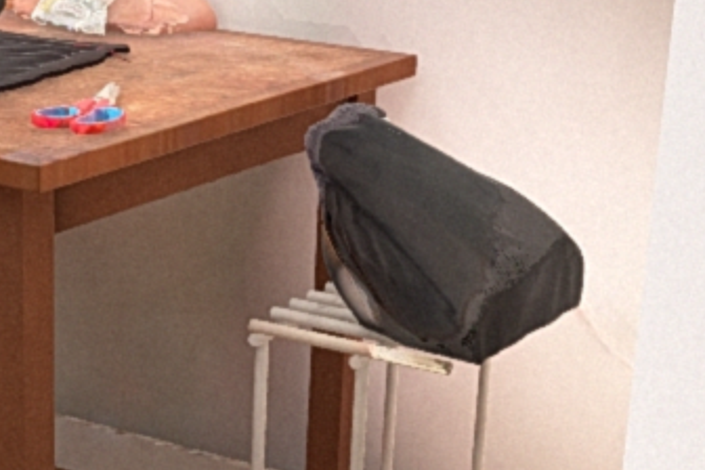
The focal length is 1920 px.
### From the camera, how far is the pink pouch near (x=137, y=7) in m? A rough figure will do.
about 2.1m

